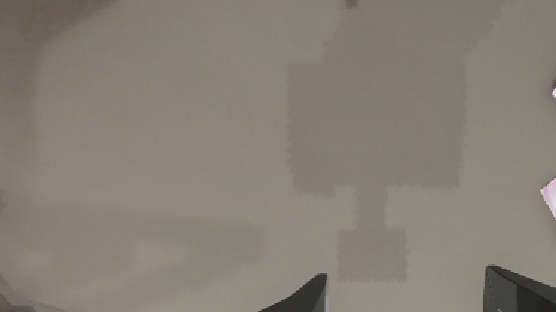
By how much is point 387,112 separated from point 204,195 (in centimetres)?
7.1

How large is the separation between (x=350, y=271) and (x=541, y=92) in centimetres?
9.3

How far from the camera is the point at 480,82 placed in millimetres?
193

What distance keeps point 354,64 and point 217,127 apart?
5.1 centimetres

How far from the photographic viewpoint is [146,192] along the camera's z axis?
21.9cm

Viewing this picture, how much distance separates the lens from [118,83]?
20.7 centimetres

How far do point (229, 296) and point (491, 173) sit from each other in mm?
107

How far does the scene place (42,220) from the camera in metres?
0.227

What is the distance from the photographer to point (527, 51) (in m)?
0.188

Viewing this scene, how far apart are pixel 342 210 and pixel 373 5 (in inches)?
2.83

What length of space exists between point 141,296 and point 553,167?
0.158 metres

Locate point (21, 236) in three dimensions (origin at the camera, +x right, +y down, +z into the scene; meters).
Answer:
(-0.092, 0.029, 0.230)

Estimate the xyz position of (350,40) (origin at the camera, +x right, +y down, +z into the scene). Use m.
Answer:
(0.024, -0.037, 0.194)

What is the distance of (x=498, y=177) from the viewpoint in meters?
0.203

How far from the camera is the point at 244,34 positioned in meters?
0.197

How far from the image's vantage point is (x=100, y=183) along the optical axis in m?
0.220

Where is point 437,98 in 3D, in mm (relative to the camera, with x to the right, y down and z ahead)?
(54, -19, 197)

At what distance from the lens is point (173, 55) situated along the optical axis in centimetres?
20.2
